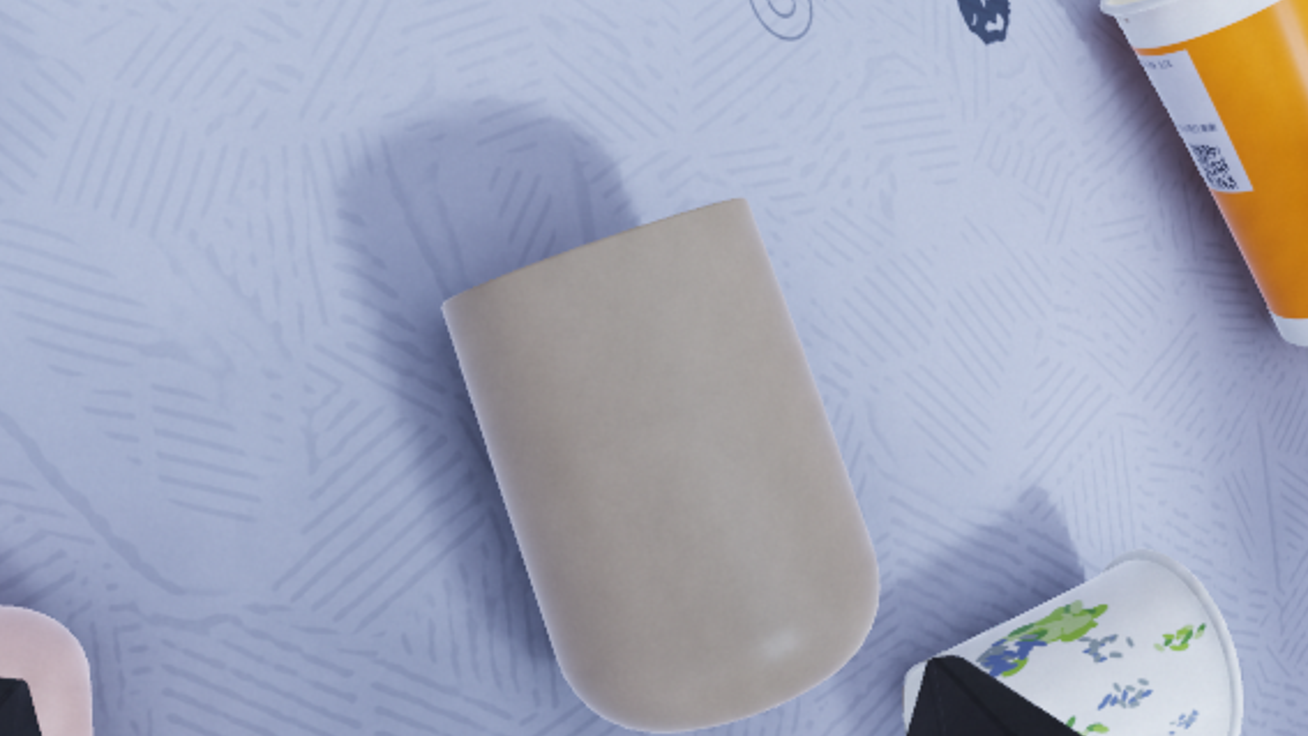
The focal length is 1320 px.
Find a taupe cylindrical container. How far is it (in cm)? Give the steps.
Position in the image: (683, 397)
Opposite edges: (594, 242), (752, 714)
Size in pixels = sqrt((752 - 594)^2 + (714 - 242)^2) = 498 px
Physical size ≈ 10.4 cm
Depth = focal length * physical size / size in pixels = 1320 * 10.4 / 498 = 27.6 cm
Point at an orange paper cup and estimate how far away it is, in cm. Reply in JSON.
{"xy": [1253, 74], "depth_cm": 36.4}
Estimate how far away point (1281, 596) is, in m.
0.42
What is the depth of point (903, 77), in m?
0.39
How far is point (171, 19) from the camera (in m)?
0.31
